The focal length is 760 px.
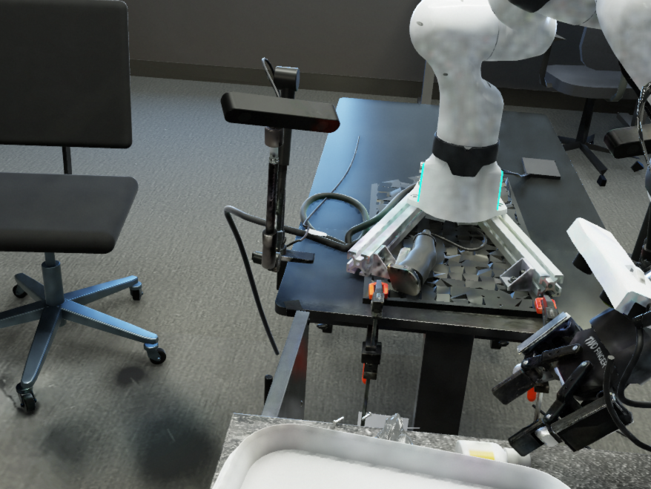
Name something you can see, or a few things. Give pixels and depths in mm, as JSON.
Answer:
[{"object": "swivel chair", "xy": [62, 52], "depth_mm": 2252}]

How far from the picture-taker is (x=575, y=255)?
1.409m

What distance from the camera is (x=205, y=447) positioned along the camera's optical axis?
2001mm

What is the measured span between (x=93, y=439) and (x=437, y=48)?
4.523 feet

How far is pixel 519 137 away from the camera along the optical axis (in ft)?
6.592

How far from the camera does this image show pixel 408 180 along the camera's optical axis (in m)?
1.695

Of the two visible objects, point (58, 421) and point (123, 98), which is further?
point (123, 98)

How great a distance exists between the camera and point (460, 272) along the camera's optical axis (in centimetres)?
131.3

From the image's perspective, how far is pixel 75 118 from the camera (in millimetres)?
2318

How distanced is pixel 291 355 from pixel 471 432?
1.301 m

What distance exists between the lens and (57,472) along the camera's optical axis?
1.889m

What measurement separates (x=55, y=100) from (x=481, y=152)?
4.836ft

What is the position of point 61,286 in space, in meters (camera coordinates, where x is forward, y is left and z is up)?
(2.300, 0.798, -0.126)

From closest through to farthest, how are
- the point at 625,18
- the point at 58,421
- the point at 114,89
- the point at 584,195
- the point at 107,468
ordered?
the point at 625,18 → the point at 584,195 → the point at 107,468 → the point at 58,421 → the point at 114,89

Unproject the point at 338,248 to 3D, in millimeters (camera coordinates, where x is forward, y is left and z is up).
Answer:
(1368, -23, -7)

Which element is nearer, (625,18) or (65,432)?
(625,18)

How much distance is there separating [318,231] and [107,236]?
805 mm

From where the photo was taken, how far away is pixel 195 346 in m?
2.415
